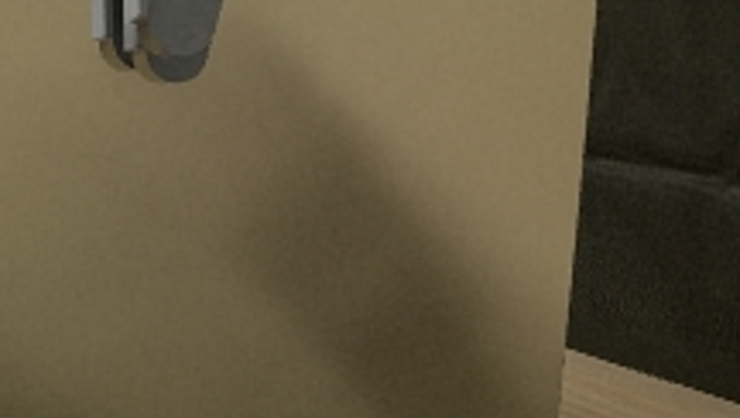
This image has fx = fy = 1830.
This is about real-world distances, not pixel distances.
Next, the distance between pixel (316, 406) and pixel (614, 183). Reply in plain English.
Around 12.6 inches.

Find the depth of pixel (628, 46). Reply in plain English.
Pixel (628, 46) sits about 30.1 inches away.

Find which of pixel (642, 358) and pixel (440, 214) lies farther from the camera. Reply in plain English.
Pixel (642, 358) is further.

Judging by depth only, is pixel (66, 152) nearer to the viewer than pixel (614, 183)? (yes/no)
Yes

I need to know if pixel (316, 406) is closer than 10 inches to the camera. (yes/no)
No

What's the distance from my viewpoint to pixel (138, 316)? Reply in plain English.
It's about 21.0 inches away.

